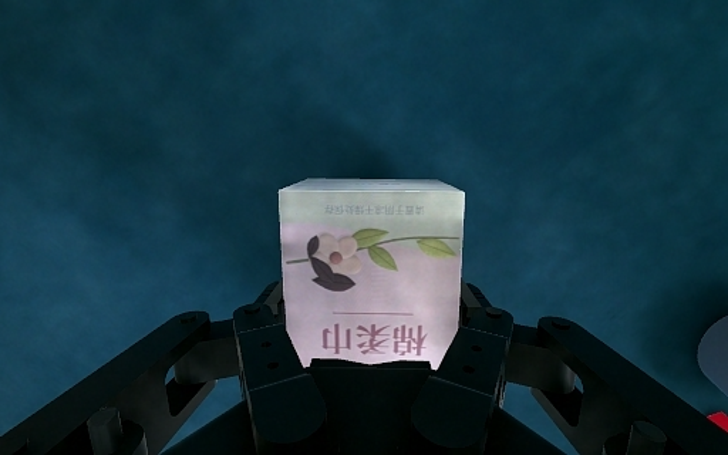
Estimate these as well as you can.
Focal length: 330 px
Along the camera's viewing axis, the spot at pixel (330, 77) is 7.0 inches out.
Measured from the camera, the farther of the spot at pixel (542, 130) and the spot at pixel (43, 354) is the spot at pixel (43, 354).
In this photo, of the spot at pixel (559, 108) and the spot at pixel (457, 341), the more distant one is the spot at pixel (559, 108).
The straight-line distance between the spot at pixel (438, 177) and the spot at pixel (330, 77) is 3.2 inches.
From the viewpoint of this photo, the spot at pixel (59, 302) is 8.5 inches away.
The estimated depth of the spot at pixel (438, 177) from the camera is 7.4 inches.
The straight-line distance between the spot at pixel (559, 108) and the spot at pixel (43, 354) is 14.3 inches.
